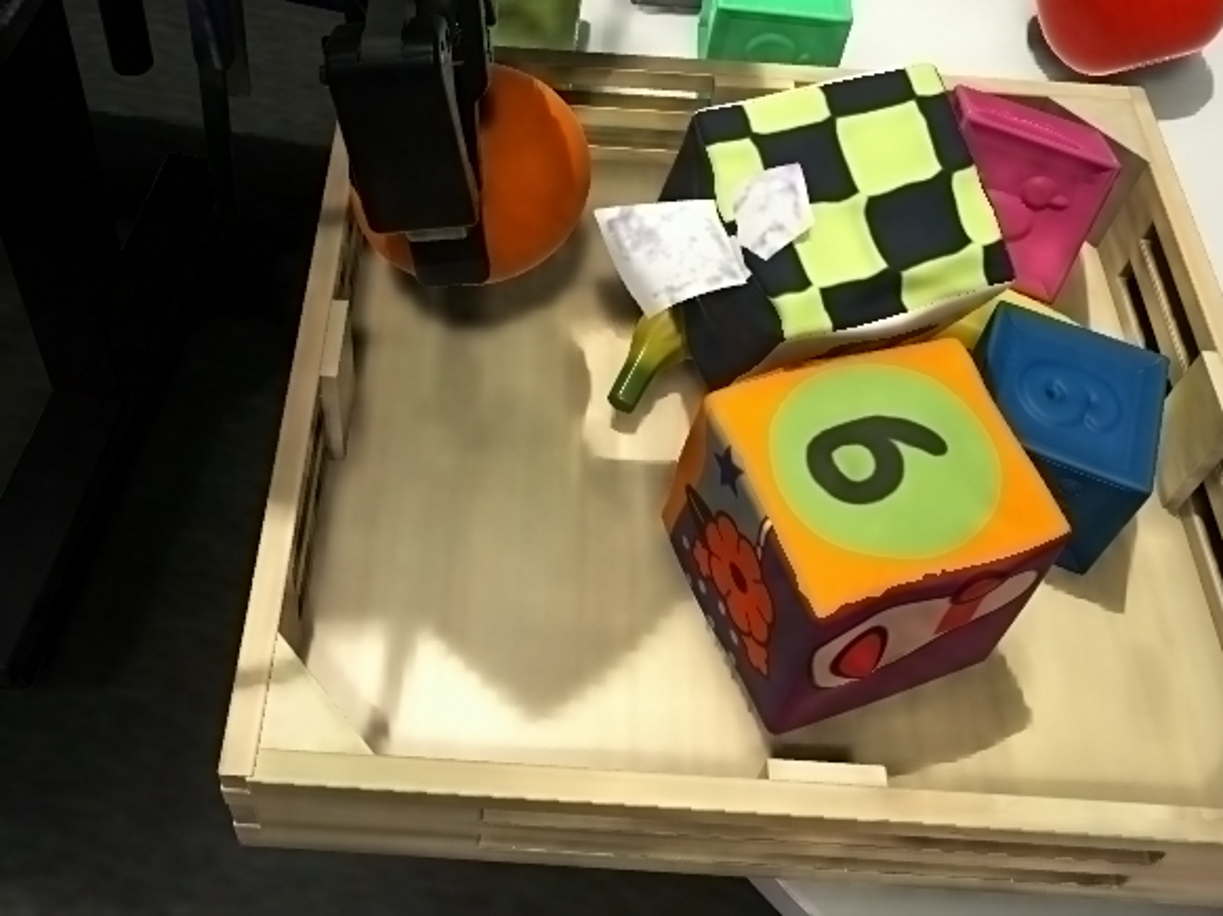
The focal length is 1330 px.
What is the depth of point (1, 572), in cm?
108.7
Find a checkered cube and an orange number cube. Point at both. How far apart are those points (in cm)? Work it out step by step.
Checkered cube: at (753, 253), depth ≈ 37.2 cm
Orange number cube: at (837, 606), depth ≈ 32.9 cm
Gap across the image ≈ 9.0 cm
Depth gap = 37.2 - 32.9 = 4.3 cm
Straight-line distance = √(gap across the image² + depth gap²) = √(9.0² + 4.3²) = 10.0 cm
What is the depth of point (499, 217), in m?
0.375
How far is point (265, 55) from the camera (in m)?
1.679
